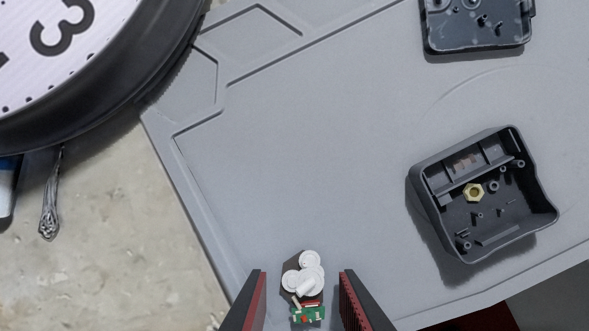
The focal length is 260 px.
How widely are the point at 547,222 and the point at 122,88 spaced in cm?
22.5

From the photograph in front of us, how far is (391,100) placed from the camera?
15.0 centimetres

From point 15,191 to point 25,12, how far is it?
0.314ft

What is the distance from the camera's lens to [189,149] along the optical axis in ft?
0.492

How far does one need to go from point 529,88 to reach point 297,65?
13.4 cm

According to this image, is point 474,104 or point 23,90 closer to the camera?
point 23,90

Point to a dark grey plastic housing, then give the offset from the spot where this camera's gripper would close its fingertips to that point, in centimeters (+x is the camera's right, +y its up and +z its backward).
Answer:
(500, 197), offset (11.0, 4.9, -0.6)

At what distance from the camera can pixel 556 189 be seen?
151 mm

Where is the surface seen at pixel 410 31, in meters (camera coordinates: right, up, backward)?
(0.067, 0.077, -0.150)

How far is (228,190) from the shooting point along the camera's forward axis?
0.150m

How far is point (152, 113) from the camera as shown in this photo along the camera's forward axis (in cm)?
14.8

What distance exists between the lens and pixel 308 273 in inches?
5.62

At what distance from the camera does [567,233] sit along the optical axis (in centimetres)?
15.1

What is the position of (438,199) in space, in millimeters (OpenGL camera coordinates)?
(76, -18, -139)

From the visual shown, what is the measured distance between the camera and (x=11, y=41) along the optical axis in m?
0.125

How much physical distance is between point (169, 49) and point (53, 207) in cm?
11.2

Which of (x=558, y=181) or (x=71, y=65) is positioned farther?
(x=558, y=181)
